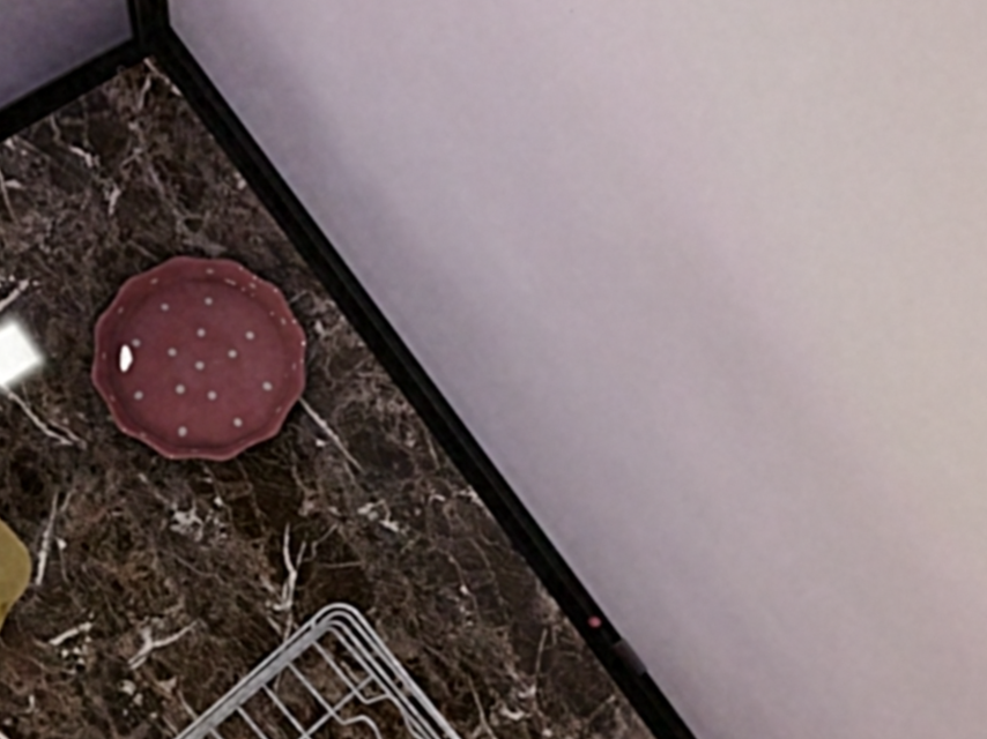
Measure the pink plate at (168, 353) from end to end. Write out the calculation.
Actual size ≈ 19.2 cm
Edge pixels: (94, 355), (303, 361)
Size in pixels = sqrt((303 - 94)^2 + (361 - 355)^2) = 209 px
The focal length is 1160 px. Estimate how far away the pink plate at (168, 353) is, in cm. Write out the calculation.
Depth = focal length * actual size / size in pixels = 1160 * 19.2 / 209 = 106.6 cm
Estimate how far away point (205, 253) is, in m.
1.14
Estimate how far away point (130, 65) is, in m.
1.20
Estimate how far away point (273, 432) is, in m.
1.09
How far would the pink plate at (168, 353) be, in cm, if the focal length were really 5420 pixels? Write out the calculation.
Depth = focal length * actual size / size in pixels = 5420 * 19.2 / 209 = 497.9 cm
